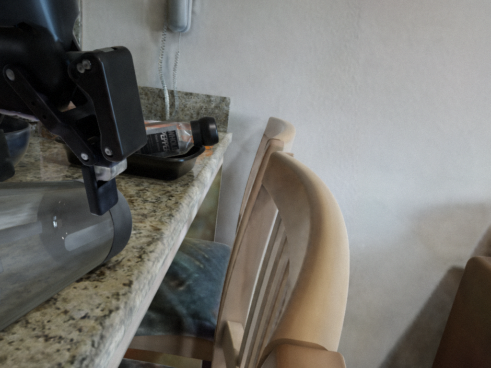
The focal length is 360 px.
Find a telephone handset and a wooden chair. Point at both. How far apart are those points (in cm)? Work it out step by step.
Telephone handset: pixel (180, 11), depth ≈ 97.8 cm
Wooden chair: pixel (317, 263), depth ≈ 20.6 cm
Difference across the image ≈ 56.2 cm
Depth difference = 97.8 - 20.6 = 77.2 cm
Straight-line distance = √(difference across the image² + depth difference²) = √(56.2² + 77.2²) = 95.5 cm
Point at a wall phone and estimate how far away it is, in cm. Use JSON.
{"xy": [163, 85], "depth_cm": 105.7}
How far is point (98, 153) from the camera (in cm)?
21.2
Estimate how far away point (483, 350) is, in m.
1.033
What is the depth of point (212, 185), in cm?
115.6
